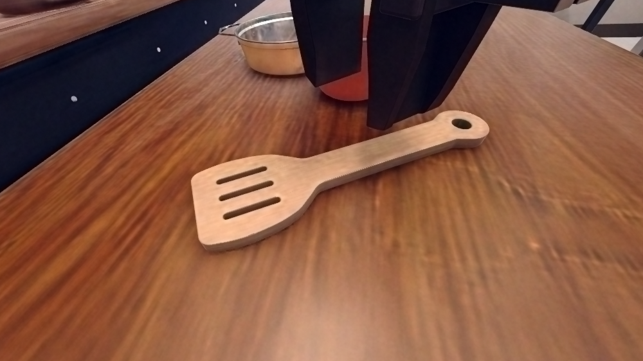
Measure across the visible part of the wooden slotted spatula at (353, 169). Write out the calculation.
True size ~ 14.6 cm
Edges: (195, 215), (489, 131)
Size in pixels = sqrt((489 - 195)**2 + (215 - 131)**2) = 306 px
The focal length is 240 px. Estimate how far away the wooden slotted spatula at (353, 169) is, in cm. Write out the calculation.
Depth = focal length * true size / size in pixels = 240 * 14.6 / 306 = 11.5 cm
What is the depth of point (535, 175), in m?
0.108
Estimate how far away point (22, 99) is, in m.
0.270
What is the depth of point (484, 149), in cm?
12.3
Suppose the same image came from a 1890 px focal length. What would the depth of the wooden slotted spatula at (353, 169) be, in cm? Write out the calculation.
Depth = focal length * true size / size in pixels = 1890 * 14.6 / 306 = 90.2 cm
